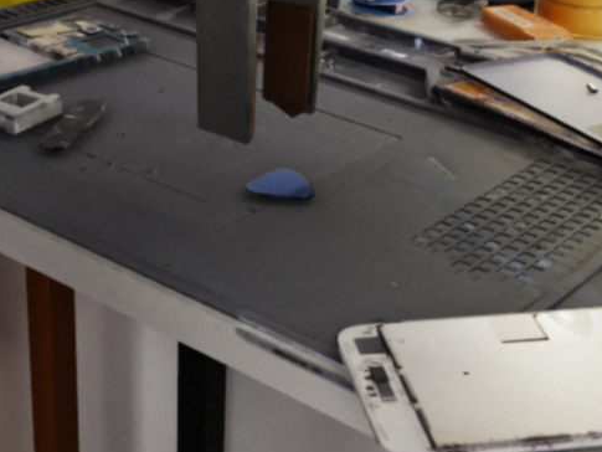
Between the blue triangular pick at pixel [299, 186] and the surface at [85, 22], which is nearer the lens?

blue triangular pick at pixel [299, 186]

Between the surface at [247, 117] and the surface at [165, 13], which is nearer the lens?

surface at [247, 117]

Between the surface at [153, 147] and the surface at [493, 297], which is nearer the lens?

surface at [493, 297]

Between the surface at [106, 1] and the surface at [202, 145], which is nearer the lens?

surface at [202, 145]

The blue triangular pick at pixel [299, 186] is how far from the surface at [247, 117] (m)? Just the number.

0.050

